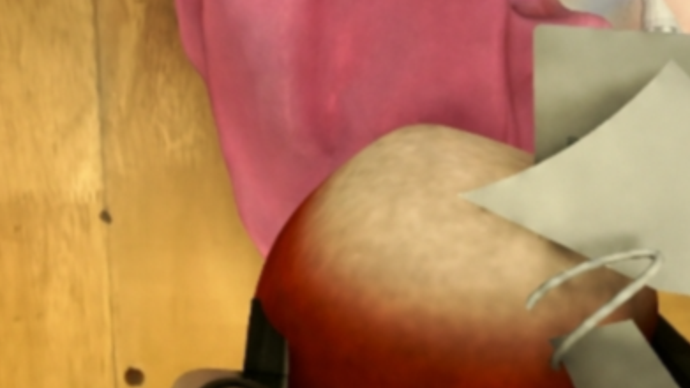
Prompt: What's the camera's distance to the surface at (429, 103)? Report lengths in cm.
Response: 22

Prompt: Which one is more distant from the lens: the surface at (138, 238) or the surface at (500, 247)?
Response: surface at (138, 238)

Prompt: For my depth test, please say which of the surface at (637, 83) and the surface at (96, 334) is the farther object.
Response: surface at (96, 334)

